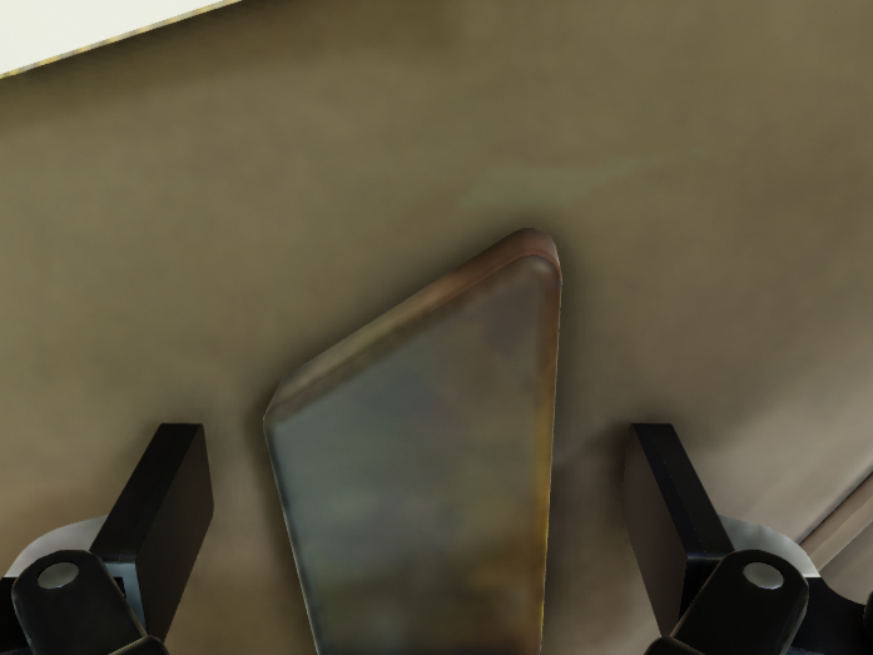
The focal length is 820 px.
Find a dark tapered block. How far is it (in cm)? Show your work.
Location: (451, 489)
Opposite edges: (264, 432), (552, 448)
Size in the image = sqrt((552 - 264)^2 + (448 - 432)^2) = 288 px
Real size: about 5.1 cm
Distance from the camera = focal length * real size / size in the image = 820 * 5.1 / 288 = 14.5 cm
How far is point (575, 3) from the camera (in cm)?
12.9
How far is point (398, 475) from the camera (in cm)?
14.9
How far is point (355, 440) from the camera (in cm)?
14.7
